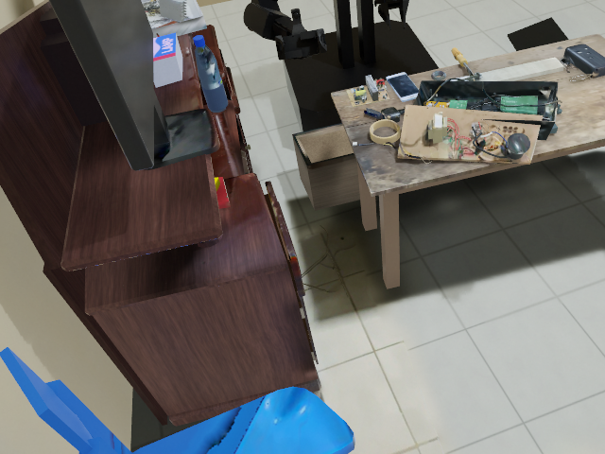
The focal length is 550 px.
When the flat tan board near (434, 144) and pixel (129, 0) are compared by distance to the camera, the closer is pixel (129, 0).
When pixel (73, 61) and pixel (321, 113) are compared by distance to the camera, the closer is pixel (73, 61).
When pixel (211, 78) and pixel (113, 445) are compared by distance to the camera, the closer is pixel (113, 445).
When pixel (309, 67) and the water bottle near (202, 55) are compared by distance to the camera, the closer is the water bottle near (202, 55).
